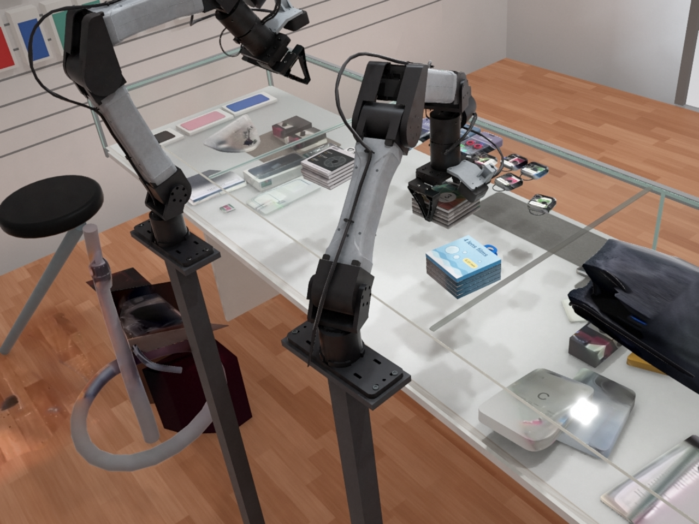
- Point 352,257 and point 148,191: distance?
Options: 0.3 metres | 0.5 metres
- 0.5 metres
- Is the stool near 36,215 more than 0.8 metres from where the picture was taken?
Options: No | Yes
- Yes
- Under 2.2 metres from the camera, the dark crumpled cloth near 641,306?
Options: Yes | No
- Yes
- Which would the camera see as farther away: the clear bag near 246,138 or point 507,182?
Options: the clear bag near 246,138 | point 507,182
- the clear bag near 246,138
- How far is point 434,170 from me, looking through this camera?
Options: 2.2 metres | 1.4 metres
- 1.4 metres
